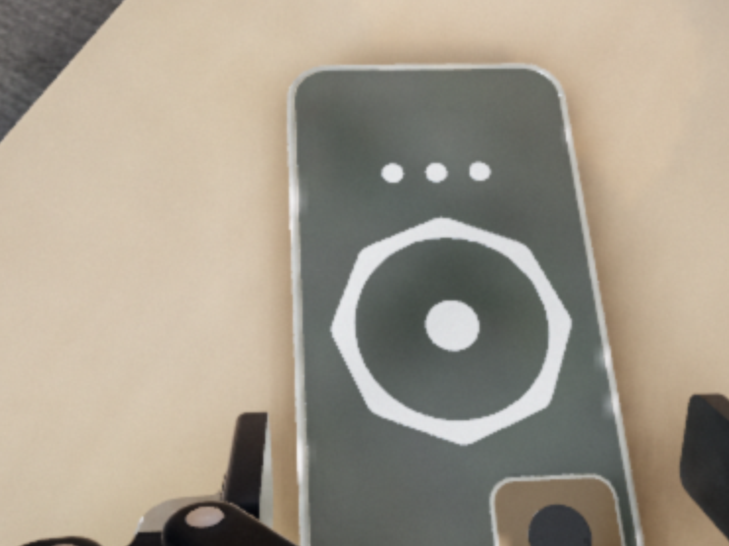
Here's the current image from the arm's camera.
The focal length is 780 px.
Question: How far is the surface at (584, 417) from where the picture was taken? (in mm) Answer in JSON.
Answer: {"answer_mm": 176}

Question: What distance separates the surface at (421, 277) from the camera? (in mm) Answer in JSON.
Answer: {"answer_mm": 187}

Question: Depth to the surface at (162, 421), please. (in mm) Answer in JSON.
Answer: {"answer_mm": 181}

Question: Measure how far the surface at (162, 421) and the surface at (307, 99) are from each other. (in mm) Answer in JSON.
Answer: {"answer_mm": 89}

